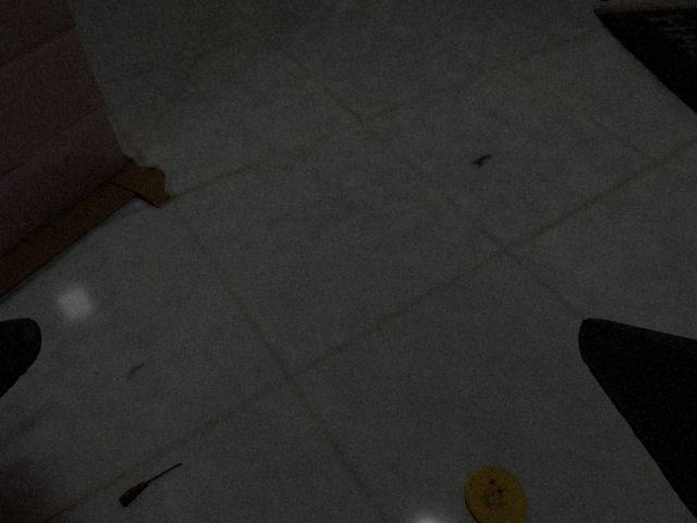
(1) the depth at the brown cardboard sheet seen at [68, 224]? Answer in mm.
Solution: 806 millimetres.
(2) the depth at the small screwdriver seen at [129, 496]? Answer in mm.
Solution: 558 millimetres.
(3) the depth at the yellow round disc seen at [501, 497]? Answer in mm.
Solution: 574 millimetres.
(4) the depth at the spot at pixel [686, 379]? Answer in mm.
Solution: 66 millimetres.
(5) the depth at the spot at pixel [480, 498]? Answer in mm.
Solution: 575 millimetres.
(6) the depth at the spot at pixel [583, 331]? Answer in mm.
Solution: 96 millimetres.
